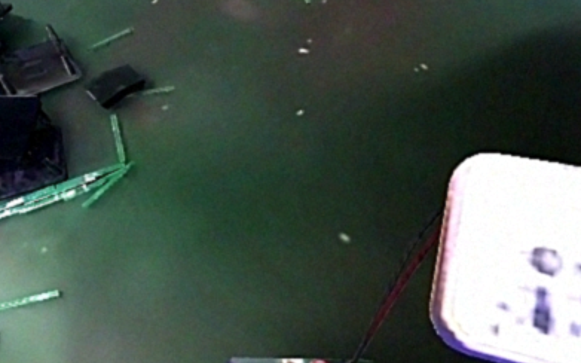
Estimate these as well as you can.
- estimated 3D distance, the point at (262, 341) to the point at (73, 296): 4in
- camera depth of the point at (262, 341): 7in
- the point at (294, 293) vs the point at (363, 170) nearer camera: the point at (294, 293)
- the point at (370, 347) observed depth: 7in
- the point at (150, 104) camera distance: 9in
